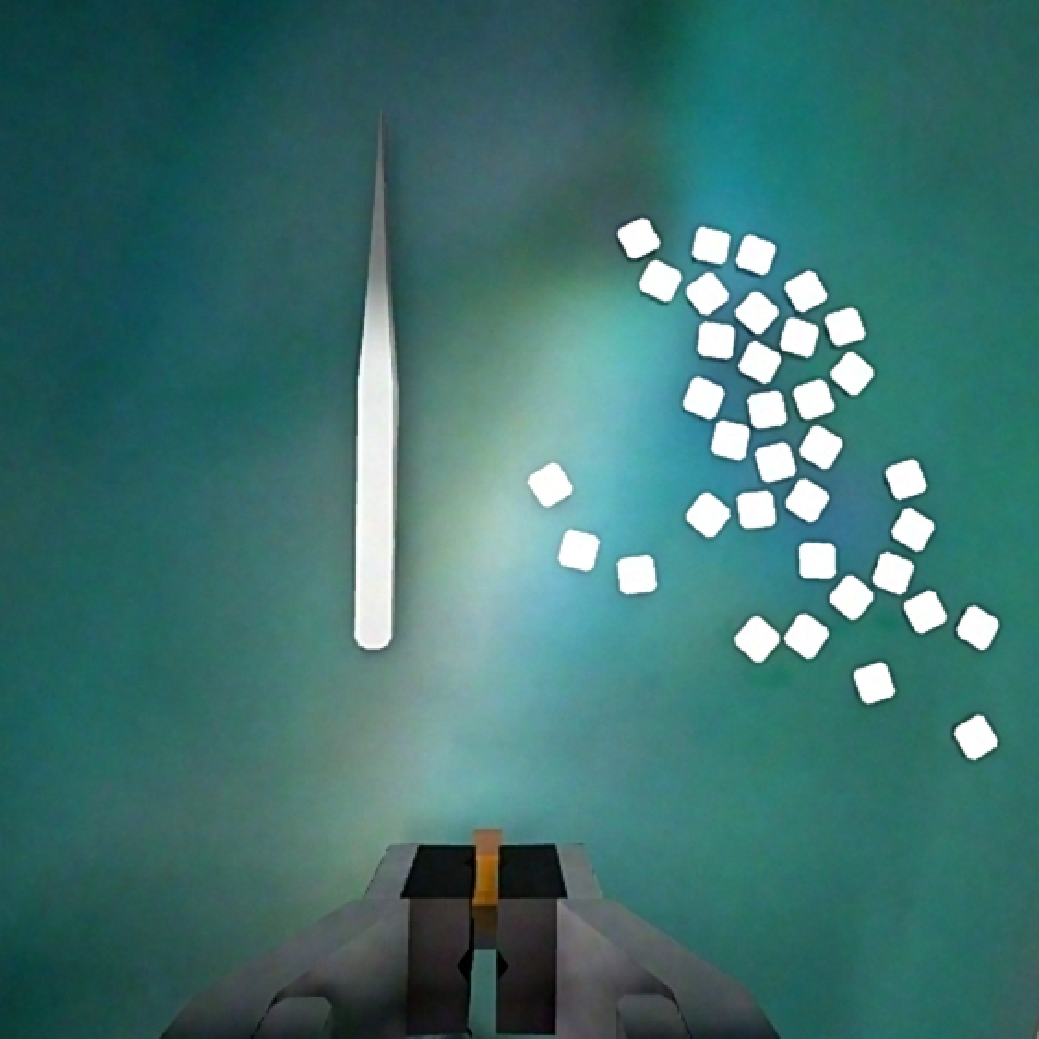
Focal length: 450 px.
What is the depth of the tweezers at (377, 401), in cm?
11.7
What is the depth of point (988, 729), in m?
0.12
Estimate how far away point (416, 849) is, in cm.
7.4
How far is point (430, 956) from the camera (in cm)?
6.1
